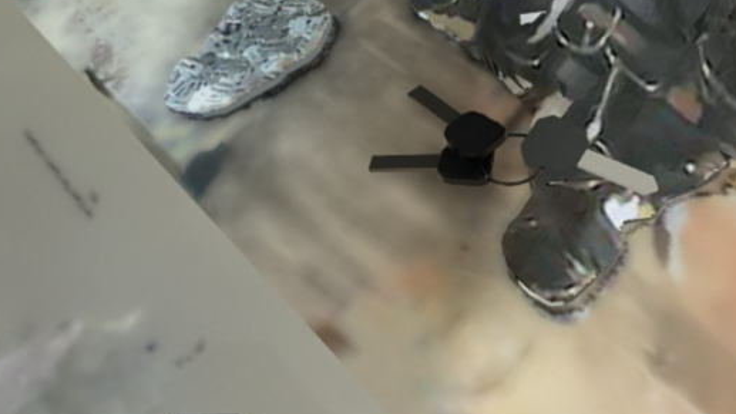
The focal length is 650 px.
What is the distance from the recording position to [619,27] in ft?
0.724

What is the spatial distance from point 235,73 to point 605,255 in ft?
0.550

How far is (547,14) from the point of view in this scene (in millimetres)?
238

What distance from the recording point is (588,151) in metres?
0.211

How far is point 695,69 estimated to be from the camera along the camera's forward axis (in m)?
0.209

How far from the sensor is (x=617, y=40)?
0.220 meters

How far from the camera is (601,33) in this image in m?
0.224

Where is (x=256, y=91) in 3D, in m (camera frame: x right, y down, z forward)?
(-0.045, -0.048, 0.272)

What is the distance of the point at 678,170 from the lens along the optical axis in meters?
0.207

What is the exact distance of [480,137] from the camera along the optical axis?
0.224m

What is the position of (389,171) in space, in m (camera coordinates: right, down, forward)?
(0.009, -0.013, 0.237)

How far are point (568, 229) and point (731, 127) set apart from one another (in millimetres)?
64

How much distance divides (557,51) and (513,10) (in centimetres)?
2.5

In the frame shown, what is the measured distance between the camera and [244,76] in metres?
0.275

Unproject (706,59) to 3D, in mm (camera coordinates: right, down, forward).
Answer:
(111, -48, 203)
